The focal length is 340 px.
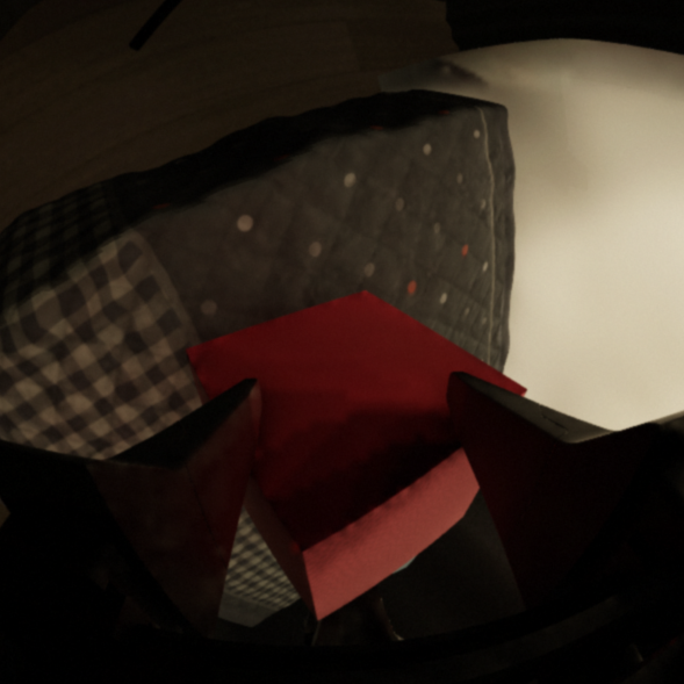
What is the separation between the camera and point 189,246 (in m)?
0.149

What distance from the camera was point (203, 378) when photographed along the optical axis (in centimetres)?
12.1

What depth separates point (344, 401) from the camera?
114 millimetres

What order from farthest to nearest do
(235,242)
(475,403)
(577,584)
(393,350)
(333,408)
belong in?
1. (235,242)
2. (393,350)
3. (333,408)
4. (475,403)
5. (577,584)

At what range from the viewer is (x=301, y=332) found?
0.148m

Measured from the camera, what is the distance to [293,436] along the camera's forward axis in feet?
0.329

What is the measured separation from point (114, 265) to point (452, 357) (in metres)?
0.154

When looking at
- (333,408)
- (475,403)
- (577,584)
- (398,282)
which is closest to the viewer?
(577,584)

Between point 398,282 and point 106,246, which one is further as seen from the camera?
point 398,282

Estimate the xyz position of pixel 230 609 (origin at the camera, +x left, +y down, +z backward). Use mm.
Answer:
(134, 331, -317)

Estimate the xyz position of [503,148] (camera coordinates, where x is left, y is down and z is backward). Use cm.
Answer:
(-14.9, -17.6, -25.5)

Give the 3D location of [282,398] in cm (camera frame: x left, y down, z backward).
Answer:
(2.0, 1.9, -11.4)

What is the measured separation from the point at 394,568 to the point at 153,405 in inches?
6.07

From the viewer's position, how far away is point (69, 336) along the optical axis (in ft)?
0.421

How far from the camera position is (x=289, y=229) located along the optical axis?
0.177m

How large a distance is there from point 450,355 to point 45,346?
7.29 inches

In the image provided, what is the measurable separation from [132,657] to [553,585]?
7.9 centimetres

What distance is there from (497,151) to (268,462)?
1.003 ft

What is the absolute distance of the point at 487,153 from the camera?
0.807ft

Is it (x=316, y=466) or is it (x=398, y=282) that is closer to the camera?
(x=316, y=466)

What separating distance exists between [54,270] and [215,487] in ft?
0.467

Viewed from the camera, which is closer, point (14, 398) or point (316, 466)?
point (316, 466)

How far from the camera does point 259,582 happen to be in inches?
12.66
